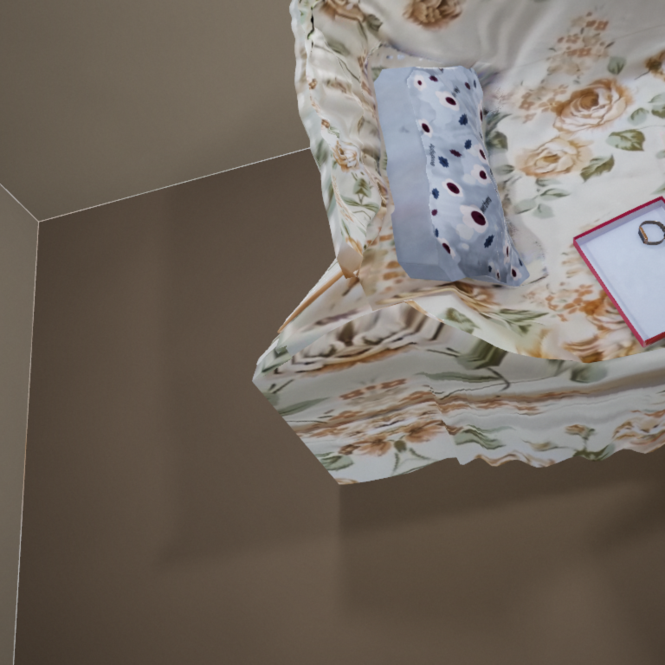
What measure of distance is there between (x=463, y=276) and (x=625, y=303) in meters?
0.368

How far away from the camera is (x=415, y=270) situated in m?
1.811

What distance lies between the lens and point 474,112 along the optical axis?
2025 mm

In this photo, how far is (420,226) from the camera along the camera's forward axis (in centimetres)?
181.8

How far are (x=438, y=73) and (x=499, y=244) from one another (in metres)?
0.425

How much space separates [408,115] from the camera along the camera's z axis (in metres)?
1.909

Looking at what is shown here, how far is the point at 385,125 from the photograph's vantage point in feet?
6.298

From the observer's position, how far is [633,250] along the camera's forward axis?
1.939m

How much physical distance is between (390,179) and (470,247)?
0.740ft

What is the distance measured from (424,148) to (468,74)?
1.045 feet

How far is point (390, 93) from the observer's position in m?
1.941

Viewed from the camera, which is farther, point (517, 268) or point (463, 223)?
point (517, 268)

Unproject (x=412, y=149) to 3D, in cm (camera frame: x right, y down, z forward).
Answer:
(17.1, -39.2, 188.8)

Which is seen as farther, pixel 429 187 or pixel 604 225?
pixel 604 225

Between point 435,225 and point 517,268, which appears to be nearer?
point 435,225

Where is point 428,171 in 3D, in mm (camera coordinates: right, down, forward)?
(202, -341, 1860)

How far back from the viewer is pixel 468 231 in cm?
184.6

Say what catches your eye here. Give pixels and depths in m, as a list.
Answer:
- blue patterned pillow (419, 113): 1.912 m
